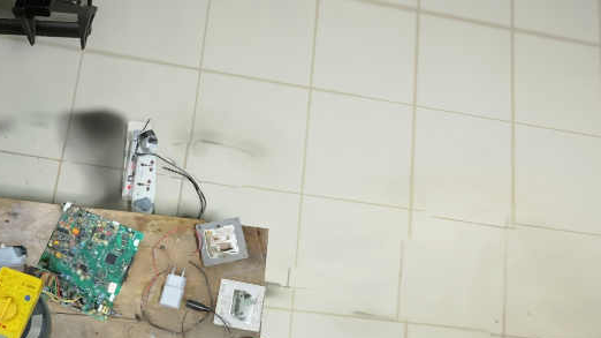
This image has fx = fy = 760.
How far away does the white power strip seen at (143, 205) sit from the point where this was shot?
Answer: about 195 centimeters
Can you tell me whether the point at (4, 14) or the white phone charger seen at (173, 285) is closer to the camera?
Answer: the white phone charger seen at (173, 285)
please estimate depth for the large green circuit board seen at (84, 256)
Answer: about 145 centimeters
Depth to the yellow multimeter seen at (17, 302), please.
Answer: about 127 centimeters
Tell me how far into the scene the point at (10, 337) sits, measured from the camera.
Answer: about 125 centimeters
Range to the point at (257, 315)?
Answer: about 148 centimeters
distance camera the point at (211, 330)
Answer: about 146 centimeters
